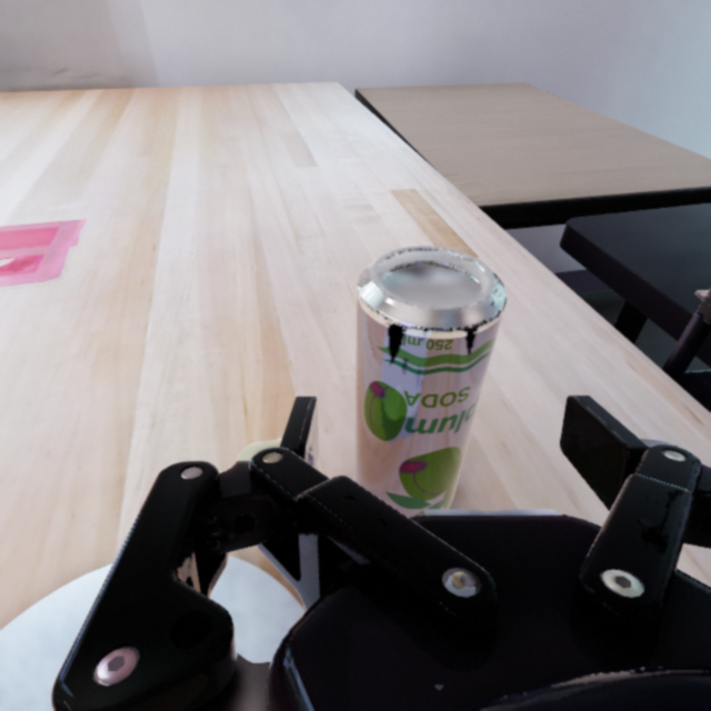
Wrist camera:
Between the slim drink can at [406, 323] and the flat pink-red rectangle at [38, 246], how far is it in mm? 462 millimetres.
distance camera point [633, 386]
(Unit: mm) 315 millimetres.
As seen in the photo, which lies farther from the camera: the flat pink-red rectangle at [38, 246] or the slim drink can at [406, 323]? The flat pink-red rectangle.
